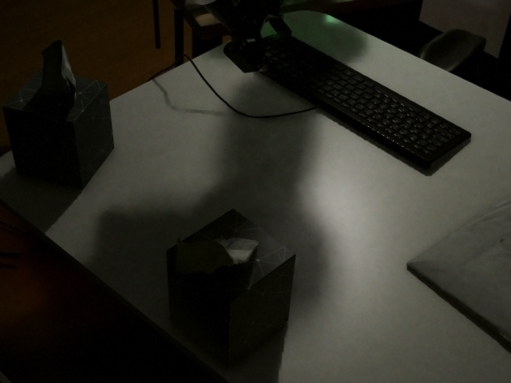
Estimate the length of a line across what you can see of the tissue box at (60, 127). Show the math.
Physical span: about 16.9 cm
Endpoints: (4, 115), (113, 140)
Span in pixels = sqrt((113 - 4)^2 + (140 - 115)^2) = 112 px
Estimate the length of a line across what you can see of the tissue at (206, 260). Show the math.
Physical span: about 8.2 cm
Endpoints: (175, 262), (248, 259)
Span in pixels = sqrt((248 - 175)^2 + (262 - 259)^2) = 73 px
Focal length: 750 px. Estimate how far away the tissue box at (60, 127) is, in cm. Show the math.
Distance from the camera = focal length * physical span / span in pixels = 750 * 16.9 / 112 = 113.2 cm
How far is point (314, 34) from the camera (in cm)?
150.3
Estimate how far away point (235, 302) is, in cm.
82.1
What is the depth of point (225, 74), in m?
1.366
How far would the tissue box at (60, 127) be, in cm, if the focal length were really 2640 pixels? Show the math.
Distance from the camera = focal length * physical span / span in pixels = 2640 * 16.9 / 112 = 398.4 cm
